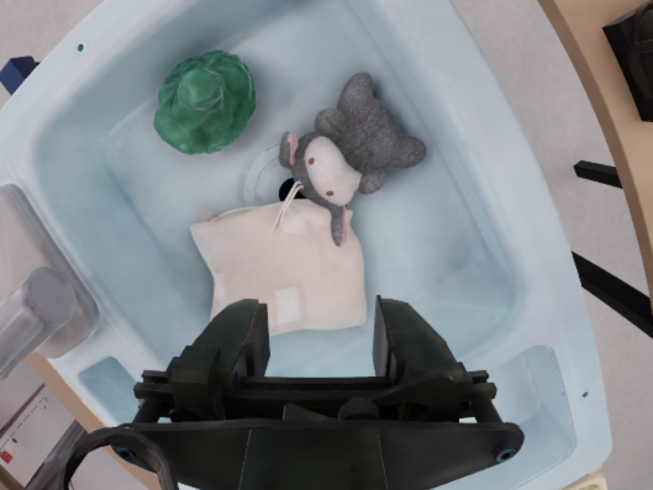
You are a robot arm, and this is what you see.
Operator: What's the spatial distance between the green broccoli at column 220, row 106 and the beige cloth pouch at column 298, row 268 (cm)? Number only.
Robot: 8.8
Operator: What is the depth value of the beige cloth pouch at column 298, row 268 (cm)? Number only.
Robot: 20.3
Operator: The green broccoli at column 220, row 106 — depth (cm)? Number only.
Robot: 16.4
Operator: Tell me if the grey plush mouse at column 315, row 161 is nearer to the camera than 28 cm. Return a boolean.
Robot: True
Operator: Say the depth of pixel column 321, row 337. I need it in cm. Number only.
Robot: 23.8
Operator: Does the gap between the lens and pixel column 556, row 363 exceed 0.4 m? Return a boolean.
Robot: False
